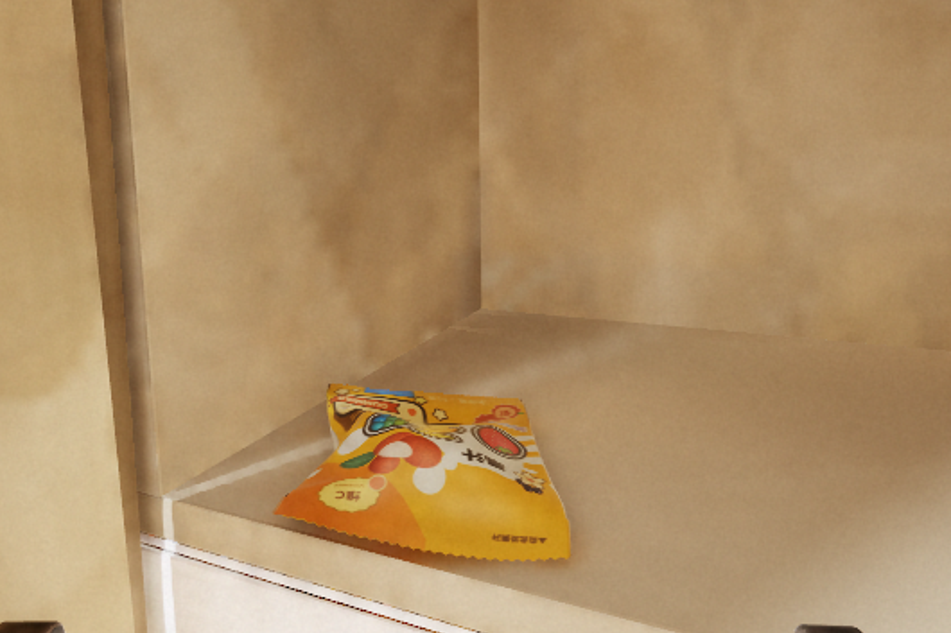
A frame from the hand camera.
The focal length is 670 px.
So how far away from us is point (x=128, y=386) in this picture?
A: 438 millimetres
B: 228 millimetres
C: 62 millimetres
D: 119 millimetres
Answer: B: 228 millimetres
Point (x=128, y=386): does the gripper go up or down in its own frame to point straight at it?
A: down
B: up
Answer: A: down
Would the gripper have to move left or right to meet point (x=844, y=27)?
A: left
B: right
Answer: B: right
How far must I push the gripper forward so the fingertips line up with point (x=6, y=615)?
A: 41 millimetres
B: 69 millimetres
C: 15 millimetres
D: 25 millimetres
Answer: B: 69 millimetres
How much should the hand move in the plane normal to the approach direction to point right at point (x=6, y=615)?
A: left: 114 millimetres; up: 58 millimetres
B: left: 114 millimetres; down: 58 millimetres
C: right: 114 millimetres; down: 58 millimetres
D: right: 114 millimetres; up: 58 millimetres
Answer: B: left: 114 millimetres; down: 58 millimetres
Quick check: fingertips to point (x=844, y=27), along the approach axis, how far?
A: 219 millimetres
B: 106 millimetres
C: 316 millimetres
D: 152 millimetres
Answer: C: 316 millimetres
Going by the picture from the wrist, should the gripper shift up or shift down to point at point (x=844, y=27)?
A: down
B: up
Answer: B: up
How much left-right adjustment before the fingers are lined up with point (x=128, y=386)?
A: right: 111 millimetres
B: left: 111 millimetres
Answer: B: left: 111 millimetres
